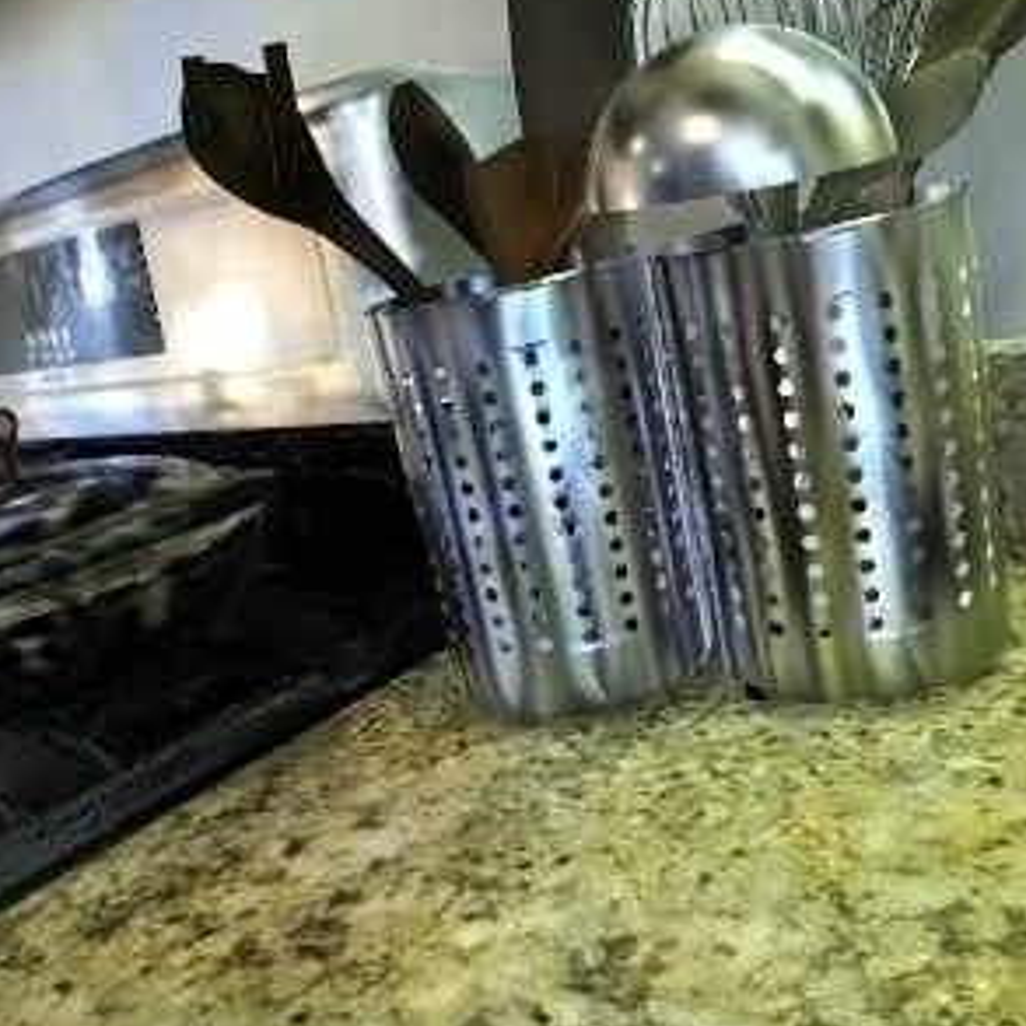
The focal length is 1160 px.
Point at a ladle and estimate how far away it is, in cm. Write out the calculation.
Position in the image: (684, 106)
Edges: (606, 106), (895, 152)
Apparent span = sqrt((895 - 606)^2 + (152 - 106)^2) = 293 px
Actual span: about 7.9 cm
Depth = focal length * actual span / apparent span = 1160 * 7.9 / 293 = 31.3 cm
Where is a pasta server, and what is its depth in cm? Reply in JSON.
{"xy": [232, 134], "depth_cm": 50.7}
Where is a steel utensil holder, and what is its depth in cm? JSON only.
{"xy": [456, 330], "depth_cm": 44.4}
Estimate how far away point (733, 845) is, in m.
0.379
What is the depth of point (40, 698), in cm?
53.4
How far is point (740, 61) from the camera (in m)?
0.302
